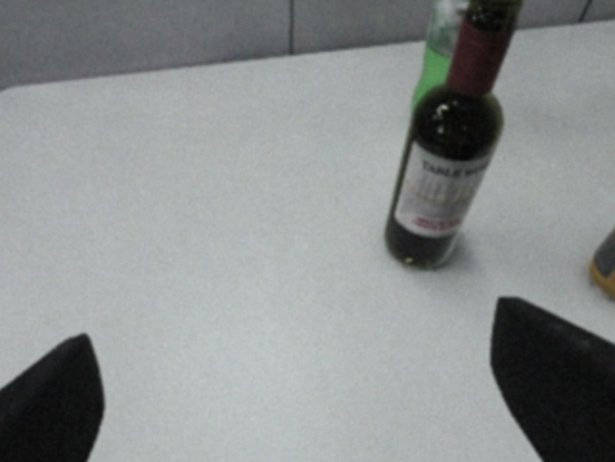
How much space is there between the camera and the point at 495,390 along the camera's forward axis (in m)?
0.380

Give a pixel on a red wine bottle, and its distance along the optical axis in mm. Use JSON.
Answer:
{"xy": [460, 154], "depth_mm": 325}

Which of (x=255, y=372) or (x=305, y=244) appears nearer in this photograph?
(x=255, y=372)

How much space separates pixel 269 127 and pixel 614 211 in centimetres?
35.8

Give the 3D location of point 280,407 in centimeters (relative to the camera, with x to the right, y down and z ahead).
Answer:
(-2.2, 13.0, 36.6)

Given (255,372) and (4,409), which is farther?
(255,372)

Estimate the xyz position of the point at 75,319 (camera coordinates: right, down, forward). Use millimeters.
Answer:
(-199, 74, 402)

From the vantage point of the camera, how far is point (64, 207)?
0.474m

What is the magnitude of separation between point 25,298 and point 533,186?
0.495m

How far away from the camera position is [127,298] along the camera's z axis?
0.415 m

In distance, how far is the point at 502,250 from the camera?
45.7 centimetres

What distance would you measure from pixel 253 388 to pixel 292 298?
83 millimetres

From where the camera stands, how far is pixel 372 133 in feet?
1.803

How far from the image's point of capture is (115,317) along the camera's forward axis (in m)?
0.404

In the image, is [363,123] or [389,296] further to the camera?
[363,123]

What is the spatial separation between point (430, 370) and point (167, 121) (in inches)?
15.37

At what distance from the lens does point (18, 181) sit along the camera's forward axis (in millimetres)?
494

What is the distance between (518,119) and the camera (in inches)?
22.34
